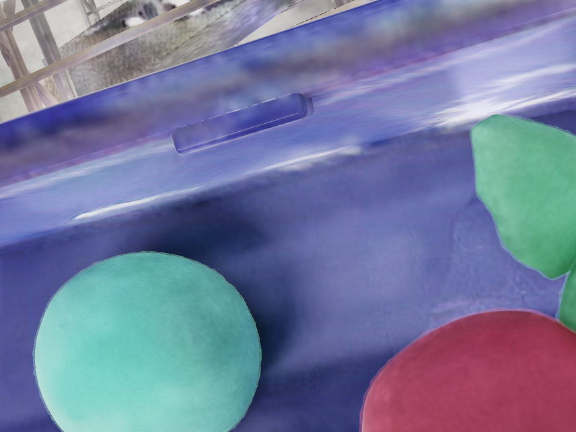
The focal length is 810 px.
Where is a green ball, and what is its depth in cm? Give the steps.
Position in the image: (159, 352)
Opposite edges: (41, 397), (251, 315)
Size in pixels = sqrt((251 - 41)**2 + (397 - 315)**2) = 225 px
Actual size ~ 6.5 cm
Depth = focal length * actual size / size in pixels = 810 * 6.5 / 225 = 23.4 cm
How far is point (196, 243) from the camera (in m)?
0.272
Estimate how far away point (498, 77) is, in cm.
16.1
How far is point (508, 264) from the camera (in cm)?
25.0
